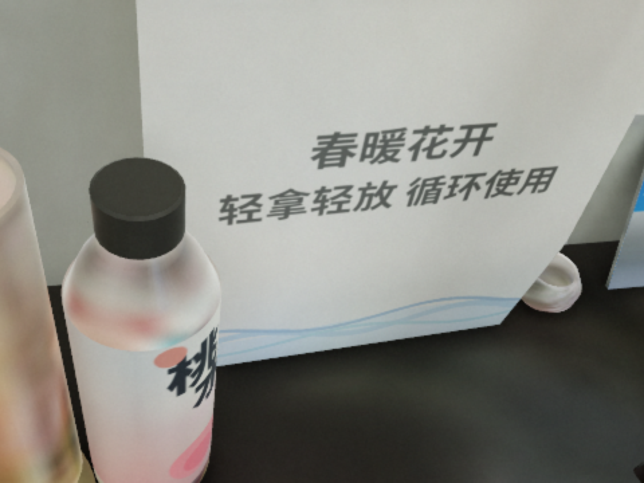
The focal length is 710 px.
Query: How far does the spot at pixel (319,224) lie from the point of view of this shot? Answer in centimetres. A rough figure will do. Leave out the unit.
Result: 37
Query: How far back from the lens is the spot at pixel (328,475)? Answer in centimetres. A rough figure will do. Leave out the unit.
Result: 43
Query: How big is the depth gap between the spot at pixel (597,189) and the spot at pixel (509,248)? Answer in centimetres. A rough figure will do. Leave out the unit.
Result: 12
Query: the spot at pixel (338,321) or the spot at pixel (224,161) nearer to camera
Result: spot at pixel (224,161)
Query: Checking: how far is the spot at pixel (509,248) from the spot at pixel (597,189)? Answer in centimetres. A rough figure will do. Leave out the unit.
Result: 16
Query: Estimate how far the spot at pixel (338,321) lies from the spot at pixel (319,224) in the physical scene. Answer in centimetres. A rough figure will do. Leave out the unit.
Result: 11
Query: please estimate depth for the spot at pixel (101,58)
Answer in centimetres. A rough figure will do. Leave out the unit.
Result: 38
